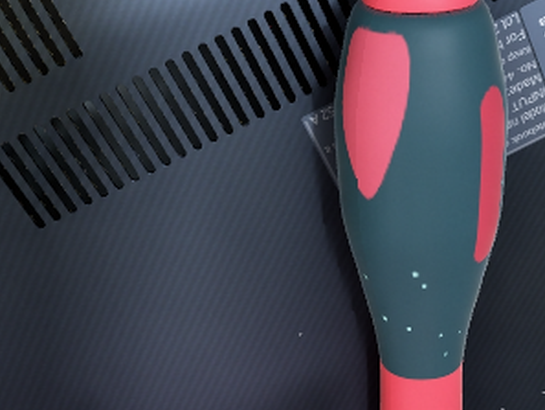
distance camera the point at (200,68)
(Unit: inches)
5.6 inches
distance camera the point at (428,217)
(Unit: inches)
5.1 inches
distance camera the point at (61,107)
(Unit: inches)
5.7 inches
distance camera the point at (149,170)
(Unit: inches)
6.0 inches
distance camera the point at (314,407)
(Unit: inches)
6.9 inches
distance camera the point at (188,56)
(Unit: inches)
5.7 inches
